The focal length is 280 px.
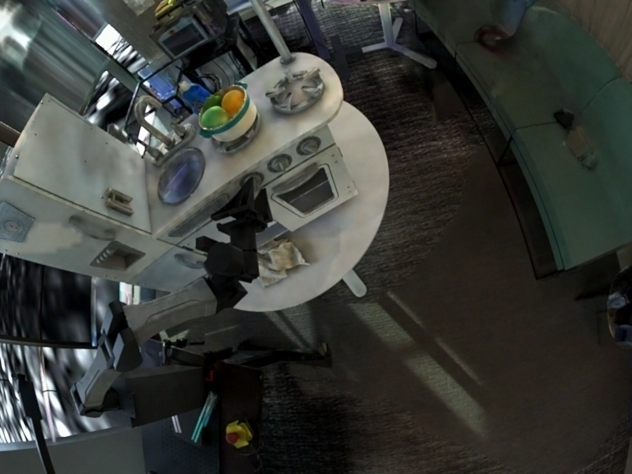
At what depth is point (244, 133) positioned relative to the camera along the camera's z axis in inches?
22.06

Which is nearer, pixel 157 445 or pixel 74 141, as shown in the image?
pixel 74 141

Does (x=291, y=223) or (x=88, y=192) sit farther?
(x=291, y=223)

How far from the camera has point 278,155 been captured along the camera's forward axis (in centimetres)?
57.6

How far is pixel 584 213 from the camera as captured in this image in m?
0.914

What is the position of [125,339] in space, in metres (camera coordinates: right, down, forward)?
(-0.319, 0.172, 0.369)

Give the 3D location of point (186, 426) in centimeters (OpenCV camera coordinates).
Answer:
(-47.2, 68.7, 77.2)

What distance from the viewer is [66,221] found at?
41.5cm

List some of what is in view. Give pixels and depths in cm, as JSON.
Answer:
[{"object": "sink basin", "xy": [174, 186], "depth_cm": 68.2}]

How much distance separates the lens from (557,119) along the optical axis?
1.049 meters

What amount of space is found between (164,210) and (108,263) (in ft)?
0.764

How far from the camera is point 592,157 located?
3.050 feet

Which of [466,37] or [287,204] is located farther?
[466,37]

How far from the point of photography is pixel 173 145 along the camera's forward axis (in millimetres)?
653

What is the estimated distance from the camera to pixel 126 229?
0.539 metres

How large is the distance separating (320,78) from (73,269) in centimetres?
79.2

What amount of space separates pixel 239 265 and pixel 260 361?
3.224 feet

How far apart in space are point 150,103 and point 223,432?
41.58 inches
